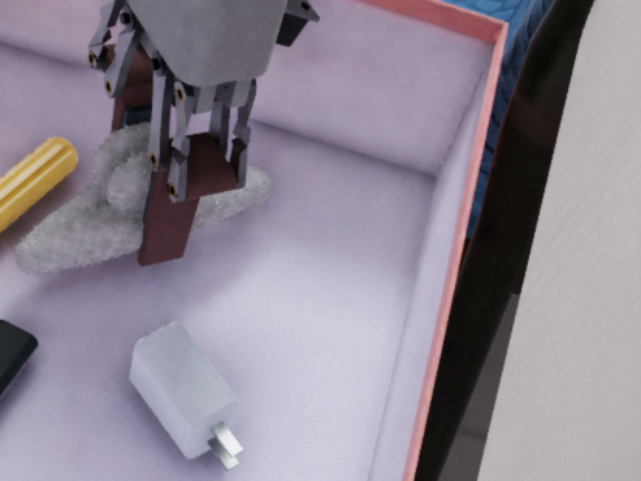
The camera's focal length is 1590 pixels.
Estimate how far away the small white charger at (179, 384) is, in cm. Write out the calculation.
Actual span ~ 6.7 cm
Endpoints: (145, 336), (238, 465)
Apparent span = sqrt((238 - 145)**2 + (465 - 336)**2) = 159 px
Depth = focal length * actual span / apparent span = 1590 * 6.7 / 159 = 67.0 cm
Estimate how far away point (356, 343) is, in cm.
73.8
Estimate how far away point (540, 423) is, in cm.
45.9
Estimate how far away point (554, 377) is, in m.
0.463
